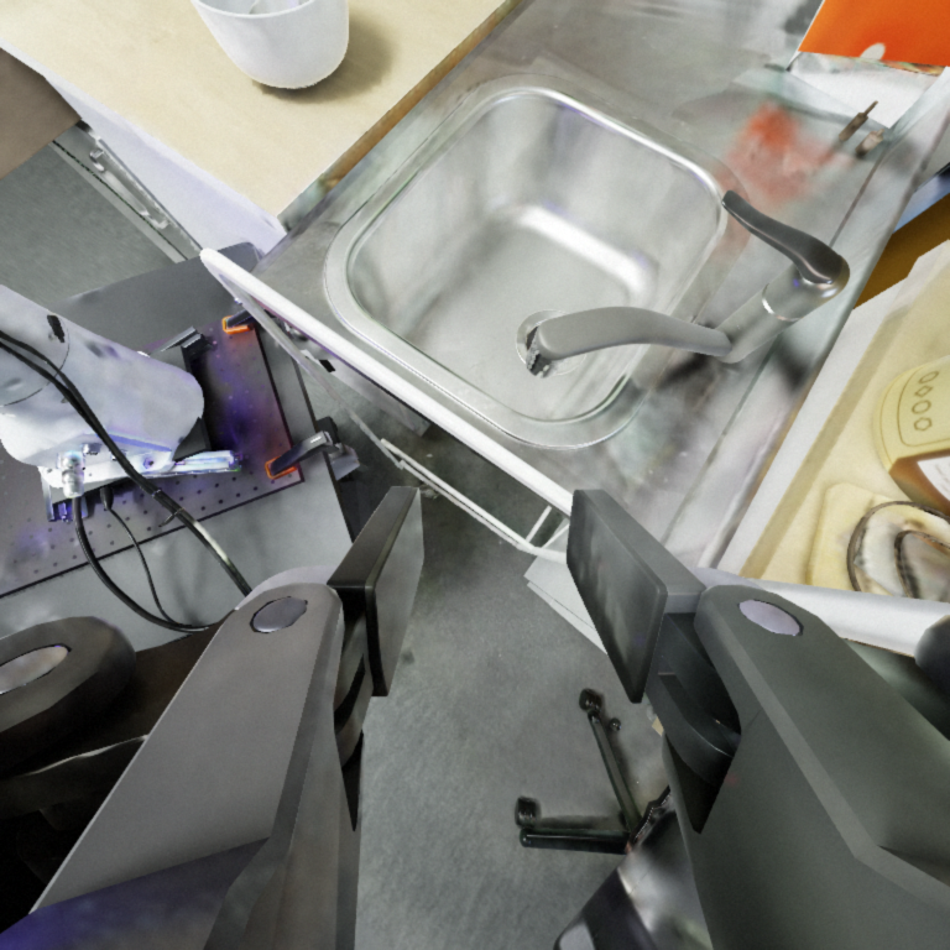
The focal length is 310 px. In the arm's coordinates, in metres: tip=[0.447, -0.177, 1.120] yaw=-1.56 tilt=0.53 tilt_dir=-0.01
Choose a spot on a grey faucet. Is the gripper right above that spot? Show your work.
Grey faucet: at (605, 323)
Where the gripper would land: (472, 537)
Offset right in the image ~ 0.074 m
Offset up in the image ~ 0.122 m
Image right, in the arm's axes = (cos(yaw), sin(yaw)) = (cos(-1.56), sin(-1.56)) = (0.011, -1.000)
Image up, in the arm's axes = (-sin(yaw), cos(yaw)) = (1.000, 0.011)
Move = offset right * image right + offset up * image up = 0.074 * (0.011, -1.000) + 0.122 * (1.000, 0.011) = (0.123, -0.073) m
New position = tip + move = (0.447, -0.177) + (0.123, -0.073) = (0.570, -0.250) m
Distance to move = sqrt(0.123**2 + (-0.073)**2) = 0.143 m
Lined up (within 0.02 m)? 0.143 >= 0.02, so no
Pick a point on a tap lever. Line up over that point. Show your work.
Tap lever: at (814, 256)
Where the gripper would land: (472, 537)
Offset right in the image ~ 0.255 m
Offset up in the image ~ 0.206 m
Image right, in the arm's axes = (cos(yaw), sin(yaw)) = (cos(-1.56), sin(-1.56)) = (0.011, -1.000)
Image up, in the arm's axes = (-sin(yaw), cos(yaw)) = (1.000, 0.011)
Move = offset right * image right + offset up * image up = 0.255 * (0.011, -1.000) + 0.206 * (1.000, 0.011) = (0.209, -0.253) m
New position = tip + move = (0.447, -0.177) + (0.209, -0.253) = (0.656, -0.430) m
Distance to move = sqrt(0.209**2 + (-0.253)**2) = 0.328 m
Lined up before the move (within 0.02 m)? 0.328 >= 0.02, so no
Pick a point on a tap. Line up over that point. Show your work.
Tap: at (768, 307)
Where the gripper would land: (472, 537)
Offset right in the image ~ 0.257 m
Offset up in the image ~ 0.196 m
Image right, in the arm's axes = (cos(yaw), sin(yaw)) = (cos(-1.56), sin(-1.56)) = (0.011, -1.000)
Image up, in the arm's axes = (-sin(yaw), cos(yaw)) = (1.000, 0.011)
Move = offset right * image right + offset up * image up = 0.257 * (0.011, -1.000) + 0.196 * (1.000, 0.011) = (0.199, -0.255) m
New position = tip + move = (0.447, -0.177) + (0.199, -0.255) = (0.646, -0.432) m
Distance to move = sqrt(0.199**2 + (-0.255)**2) = 0.323 m
Lined up before the move (within 0.02 m)? 0.323 >= 0.02, so no
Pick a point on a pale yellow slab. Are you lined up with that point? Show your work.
Pale yellow slab: at (841, 520)
Where the gripper would land: (472, 537)
Offset right in the image ~ 0.341 m
Offset up in the image ~ 0.013 m
Image right, in the arm's axes = (cos(yaw), sin(yaw)) = (cos(-1.56), sin(-1.56)) = (0.011, -1.000)
Image up, in the arm's axes = (-sin(yaw), cos(yaw)) = (1.000, 0.011)
Move = offset right * image right + offset up * image up = 0.341 * (0.011, -1.000) + 0.013 * (1.000, 0.011) = (0.017, -0.341) m
New position = tip + move = (0.447, -0.177) + (0.017, -0.341) = (0.464, -0.518) m
Distance to move = sqrt(0.017**2 + (-0.341)**2) = 0.341 m
Lined up (within 0.02 m)? 0.341 >= 0.02, so no
